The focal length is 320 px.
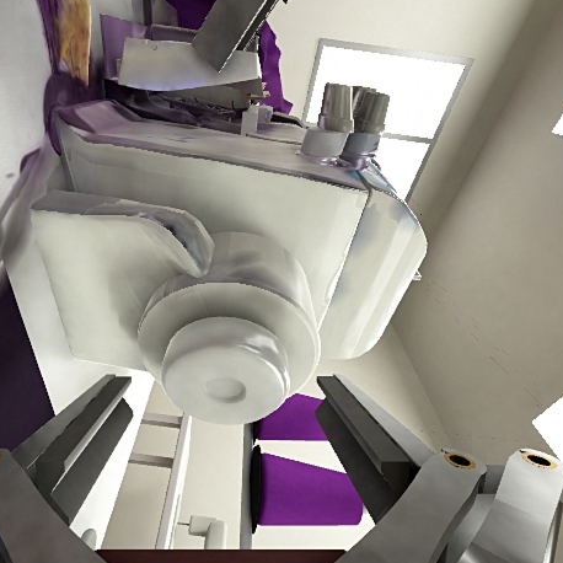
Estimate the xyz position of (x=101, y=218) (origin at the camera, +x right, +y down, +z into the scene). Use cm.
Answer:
(-8.7, -2.9, 14.1)

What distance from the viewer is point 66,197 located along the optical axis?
152mm

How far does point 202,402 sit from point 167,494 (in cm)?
140.8

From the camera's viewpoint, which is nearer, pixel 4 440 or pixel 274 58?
pixel 4 440

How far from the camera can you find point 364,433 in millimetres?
100

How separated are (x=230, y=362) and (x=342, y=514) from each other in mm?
283

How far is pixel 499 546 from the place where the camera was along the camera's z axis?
57 millimetres

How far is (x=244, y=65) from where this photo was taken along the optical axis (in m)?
0.21

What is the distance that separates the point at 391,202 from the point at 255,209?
7.5cm

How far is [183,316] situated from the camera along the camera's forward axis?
0.15 metres

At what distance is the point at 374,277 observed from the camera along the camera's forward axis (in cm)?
22.1

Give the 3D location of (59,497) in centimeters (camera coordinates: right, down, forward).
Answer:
(-6.1, 5.8, 7.3)

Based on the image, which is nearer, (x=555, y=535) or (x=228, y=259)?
(x=555, y=535)

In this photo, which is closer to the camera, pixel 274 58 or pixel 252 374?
pixel 252 374

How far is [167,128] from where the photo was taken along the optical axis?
209 millimetres

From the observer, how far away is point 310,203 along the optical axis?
0.19 metres

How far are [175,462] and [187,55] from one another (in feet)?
5.03
